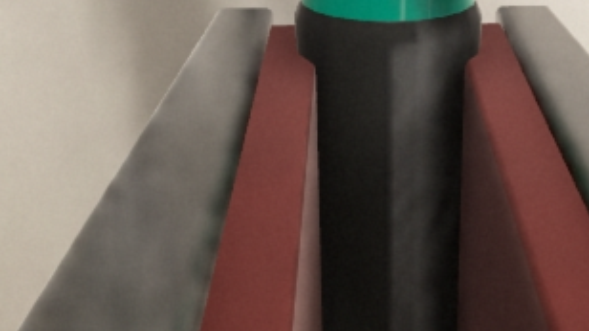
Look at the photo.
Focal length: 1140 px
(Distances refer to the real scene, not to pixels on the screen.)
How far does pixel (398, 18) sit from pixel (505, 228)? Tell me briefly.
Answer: Around 1.8 cm, point to point.
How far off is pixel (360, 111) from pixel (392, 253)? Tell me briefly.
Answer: 0.9 cm or so.
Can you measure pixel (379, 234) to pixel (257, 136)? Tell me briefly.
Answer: ~1.5 cm
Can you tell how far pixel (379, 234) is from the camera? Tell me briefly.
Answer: 6.6 cm or so.
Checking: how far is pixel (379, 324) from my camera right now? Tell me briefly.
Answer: It's about 6.9 cm away.
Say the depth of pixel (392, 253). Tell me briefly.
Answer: 6.7 cm, roughly.
